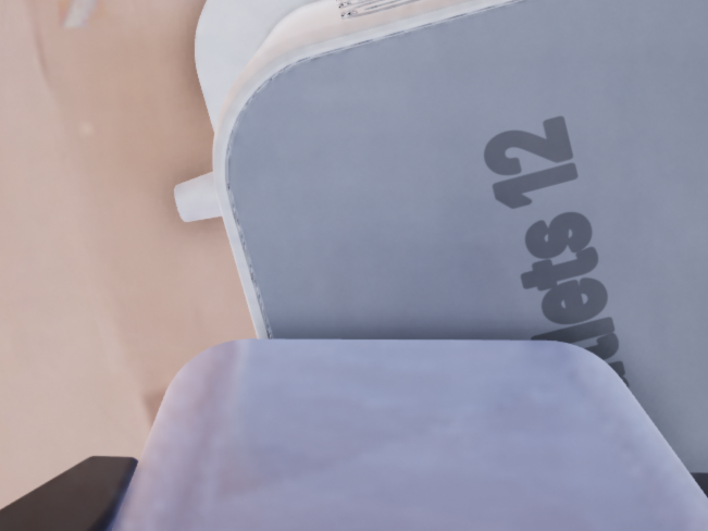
the spot at pixel <573, 399>-to-spot at pixel <286, 185> depth gap (m) = 0.030
the spot at pixel <373, 190> range from camera (m) = 0.132
the spot at pixel <497, 211> z distance from camera (m) = 0.133
